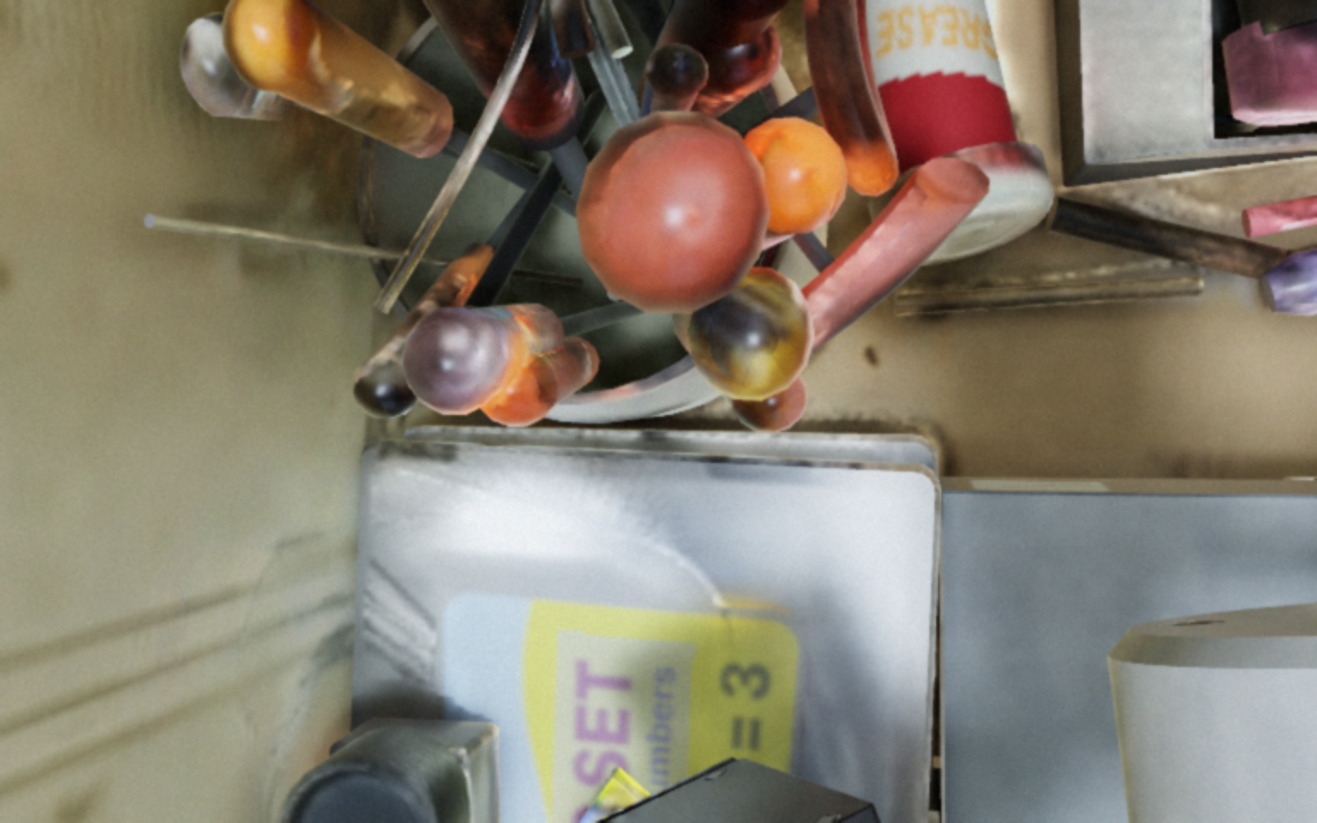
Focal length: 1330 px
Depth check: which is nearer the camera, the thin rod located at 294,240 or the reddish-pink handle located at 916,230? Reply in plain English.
Comparing the thin rod located at 294,240 and the reddish-pink handle located at 916,230, the smaller distance from the camera belongs to the reddish-pink handle.
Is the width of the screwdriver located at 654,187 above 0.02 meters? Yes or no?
Yes
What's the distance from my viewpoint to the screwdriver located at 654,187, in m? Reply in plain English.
From where the picture was taken, the screwdriver located at 654,187 is about 0.239 meters away.
